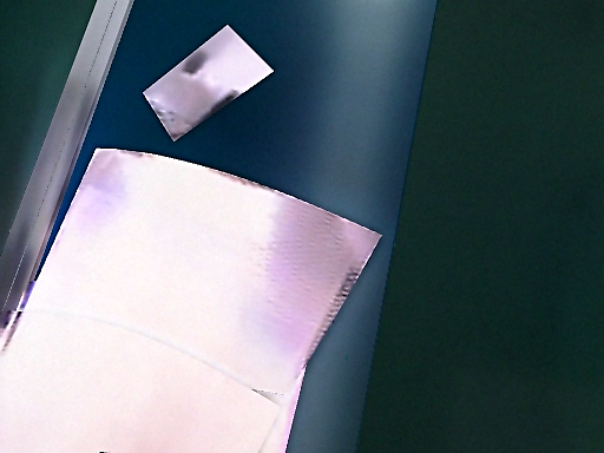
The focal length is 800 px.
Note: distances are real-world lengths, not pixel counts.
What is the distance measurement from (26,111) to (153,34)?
175 millimetres

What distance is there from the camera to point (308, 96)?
0.947m

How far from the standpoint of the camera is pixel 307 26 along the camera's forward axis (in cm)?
98.0

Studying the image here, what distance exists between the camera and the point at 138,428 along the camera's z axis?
30.97 inches

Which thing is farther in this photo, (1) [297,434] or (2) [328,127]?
(2) [328,127]

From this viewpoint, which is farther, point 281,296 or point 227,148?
point 227,148

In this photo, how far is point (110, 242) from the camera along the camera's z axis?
85.0cm

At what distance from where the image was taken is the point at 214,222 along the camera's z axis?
872 millimetres

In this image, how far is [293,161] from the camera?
91.5 cm

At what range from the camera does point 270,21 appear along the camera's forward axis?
3.206ft

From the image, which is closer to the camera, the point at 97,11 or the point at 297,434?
the point at 297,434

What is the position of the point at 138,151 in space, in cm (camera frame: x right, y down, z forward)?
(-18.4, -8.4, 89.8)

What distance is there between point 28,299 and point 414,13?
575 mm

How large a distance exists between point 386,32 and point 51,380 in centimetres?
56.5

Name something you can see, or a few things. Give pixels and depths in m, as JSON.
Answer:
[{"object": "white rail", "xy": [51, 168], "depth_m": 0.863}, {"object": "loose white sheet", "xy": [218, 59], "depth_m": 0.948}]

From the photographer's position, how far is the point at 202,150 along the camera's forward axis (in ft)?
2.977

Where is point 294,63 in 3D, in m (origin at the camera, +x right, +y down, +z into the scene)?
(-0.009, -0.197, 0.960)

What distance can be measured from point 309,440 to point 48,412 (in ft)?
0.852
